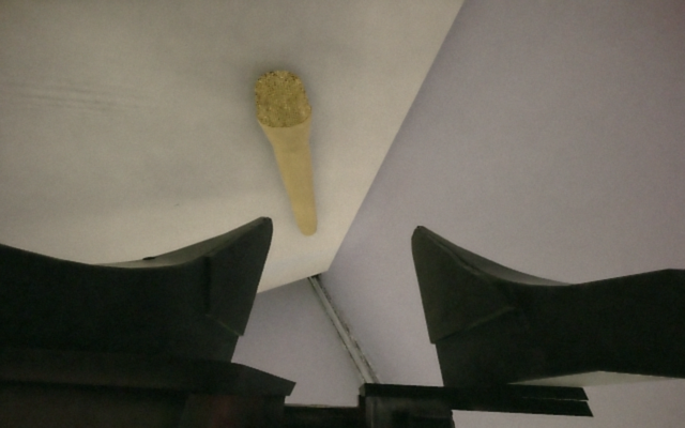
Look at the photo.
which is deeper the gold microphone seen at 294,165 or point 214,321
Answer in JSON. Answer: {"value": "gold microphone seen at 294,165"}
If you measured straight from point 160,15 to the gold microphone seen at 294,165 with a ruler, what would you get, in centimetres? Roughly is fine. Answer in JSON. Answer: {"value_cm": 14}
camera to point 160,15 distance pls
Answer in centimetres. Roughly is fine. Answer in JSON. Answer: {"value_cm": 16}
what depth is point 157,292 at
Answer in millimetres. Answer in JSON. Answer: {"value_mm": 64}
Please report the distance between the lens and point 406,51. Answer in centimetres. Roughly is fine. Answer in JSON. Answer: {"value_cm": 28}
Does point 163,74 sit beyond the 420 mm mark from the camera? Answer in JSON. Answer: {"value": false}
